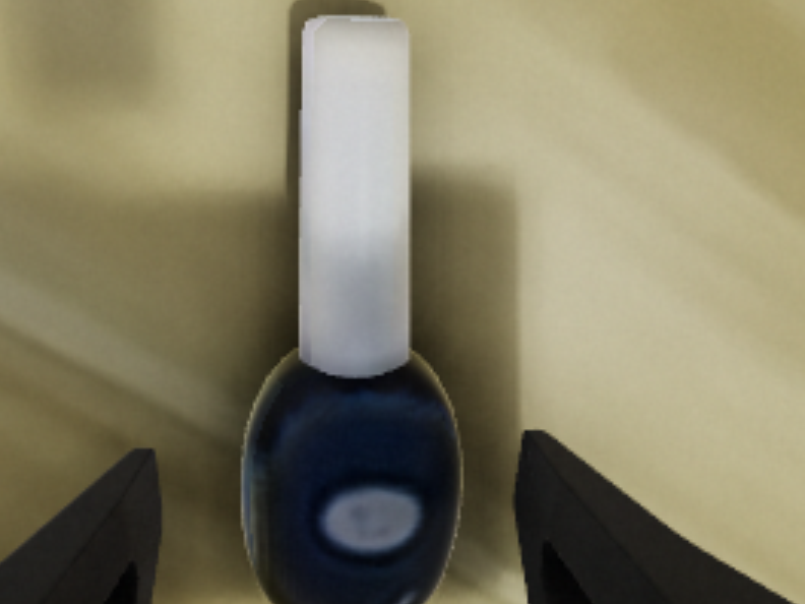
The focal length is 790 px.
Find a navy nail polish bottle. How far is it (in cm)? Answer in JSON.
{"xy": [339, 547], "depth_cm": 11.3}
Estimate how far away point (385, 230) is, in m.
0.107
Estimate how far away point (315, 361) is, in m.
0.111
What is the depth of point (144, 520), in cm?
10.4
